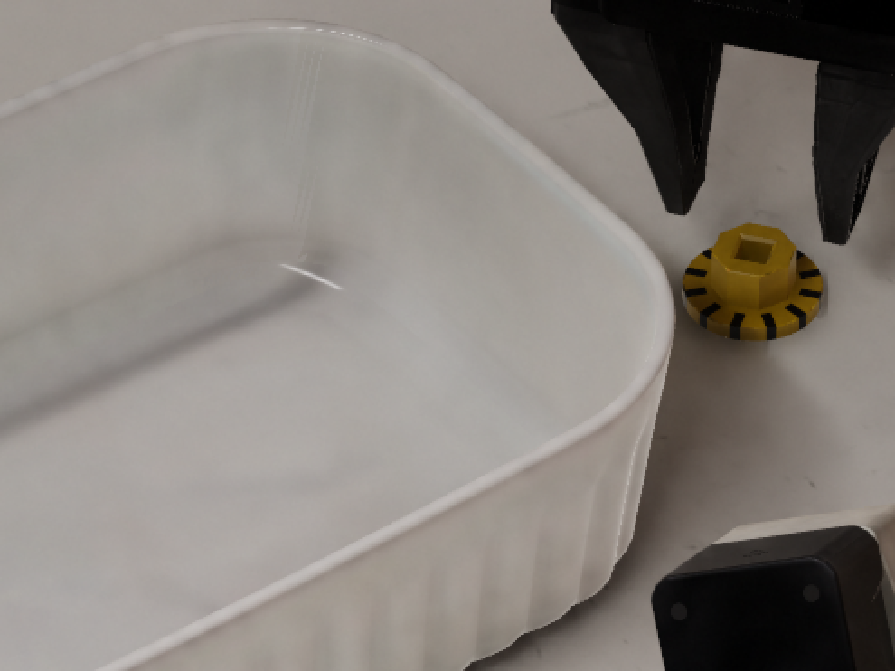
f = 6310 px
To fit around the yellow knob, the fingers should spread 0.1 ft.
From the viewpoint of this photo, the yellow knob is 4.7 ft away.
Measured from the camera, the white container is 4.6 ft away.
